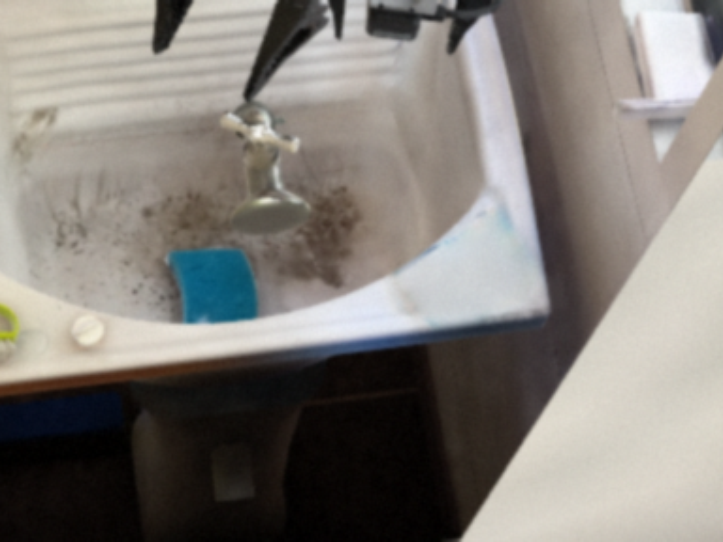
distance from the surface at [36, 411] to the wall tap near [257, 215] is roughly 3.8ft
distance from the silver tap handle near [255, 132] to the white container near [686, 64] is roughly 1.2ft
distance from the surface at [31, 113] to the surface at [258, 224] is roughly 1.6ft
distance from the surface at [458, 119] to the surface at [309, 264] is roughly 0.9ft
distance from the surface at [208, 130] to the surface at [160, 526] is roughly 2.3ft
